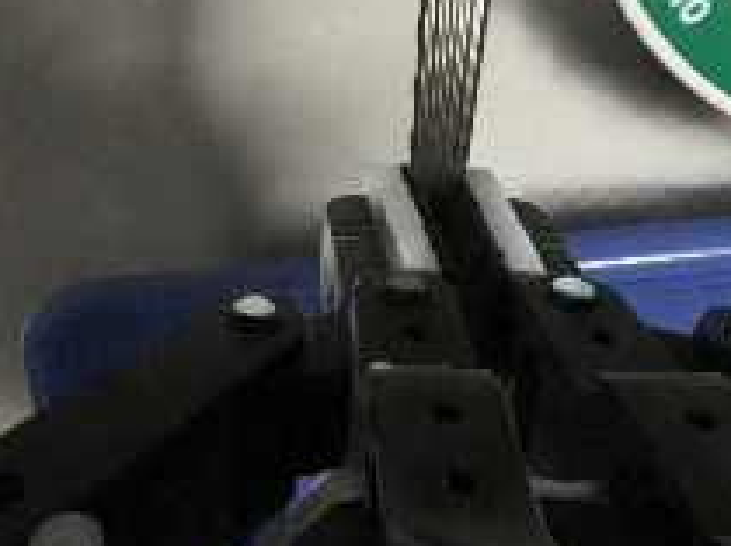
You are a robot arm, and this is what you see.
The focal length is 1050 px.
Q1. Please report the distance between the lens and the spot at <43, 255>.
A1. 29.2 centimetres

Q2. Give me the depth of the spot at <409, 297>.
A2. 12.5 centimetres

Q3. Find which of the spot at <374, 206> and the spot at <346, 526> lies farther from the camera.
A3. the spot at <374, 206>

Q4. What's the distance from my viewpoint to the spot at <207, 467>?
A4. 10.8 centimetres

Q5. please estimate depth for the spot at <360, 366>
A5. 11.3 centimetres

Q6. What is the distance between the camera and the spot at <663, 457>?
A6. 9.6 centimetres

